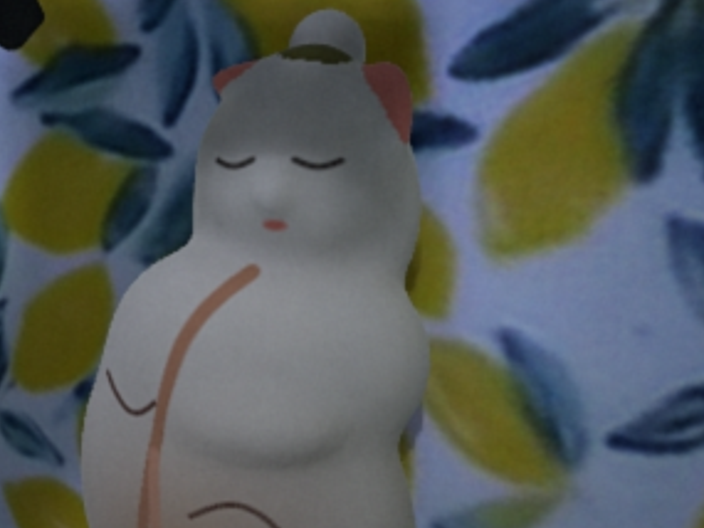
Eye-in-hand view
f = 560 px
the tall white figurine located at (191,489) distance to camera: 12.1 centimeters
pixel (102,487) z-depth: 12.9 centimeters
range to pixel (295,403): 11.9 centimeters
